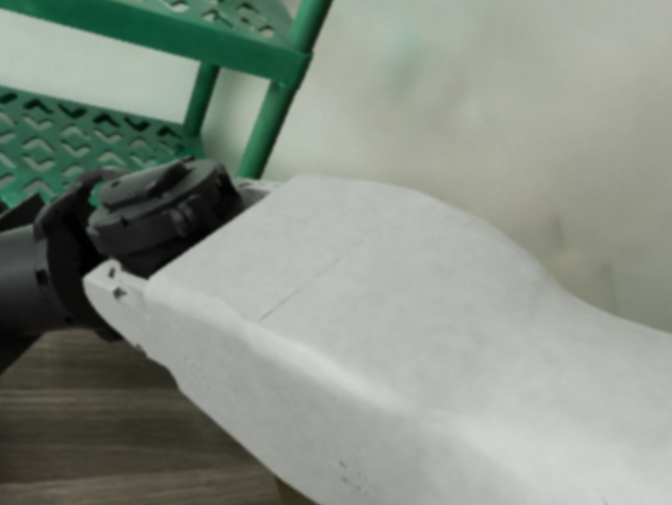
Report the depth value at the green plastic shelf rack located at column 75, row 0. 39.4cm
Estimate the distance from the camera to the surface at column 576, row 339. 16.9cm
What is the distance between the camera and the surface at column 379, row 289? 18.9cm
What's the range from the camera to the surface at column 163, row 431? 47.7cm
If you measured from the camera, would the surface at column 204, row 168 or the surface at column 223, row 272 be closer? the surface at column 223, row 272
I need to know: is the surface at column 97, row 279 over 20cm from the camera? yes
